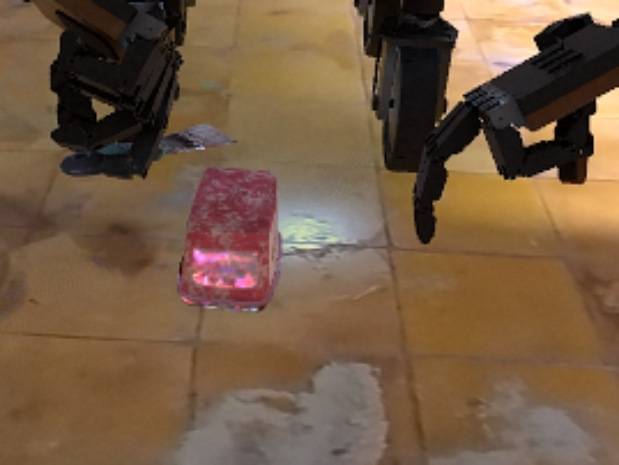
Input: What is the distance between the camera and point [242, 293] (cm)?
Output: About 105.4 cm
Input: How far does the putty knife at pixel [187, 136] lie from the point of view of this shot (cm)?
Output: About 110.7 cm
Input: Point [212, 302]: less than 70 cm from camera? Answer yes or no.
Output: No
Input: When you look at this photo, can you tell me which of the two, point [113, 120] or point [380, 42], is positioned farther away from the camera that took it?
Output: Point [380, 42]
Input: Let me know the depth of point [436, 162]. Use cm.
Output: About 103.1 cm
